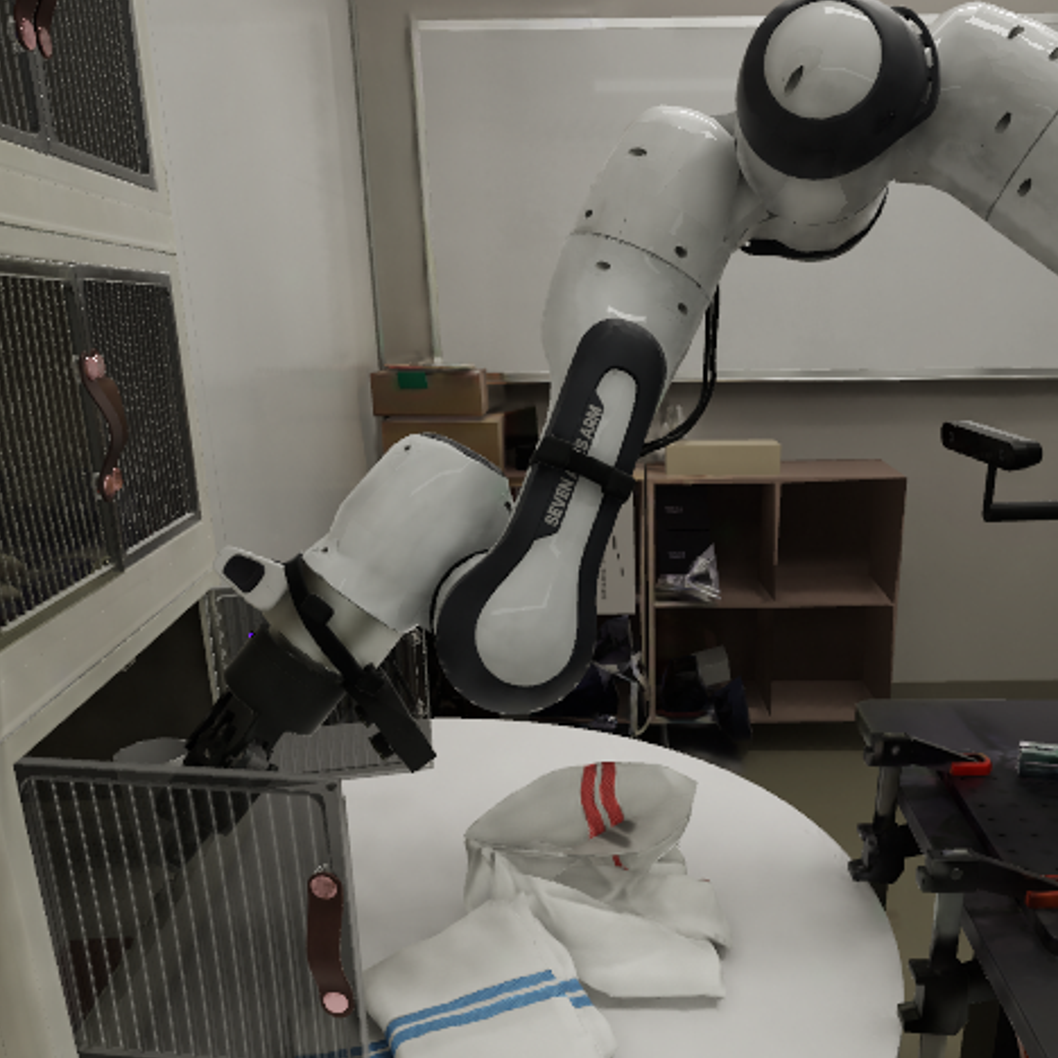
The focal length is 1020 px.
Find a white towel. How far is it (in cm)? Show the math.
Position in the image: (622, 937)
Endpoints: (466, 880), (709, 880)
Size in pixels = 709 - 466 = 243 px
Actual size: about 19.9 cm
Distance = focal length * actual size / size in pixels = 1020 * 19.9 / 243 = 83.5 cm
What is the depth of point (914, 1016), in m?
0.73
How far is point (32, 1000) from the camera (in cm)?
57.4
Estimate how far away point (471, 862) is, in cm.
80.6
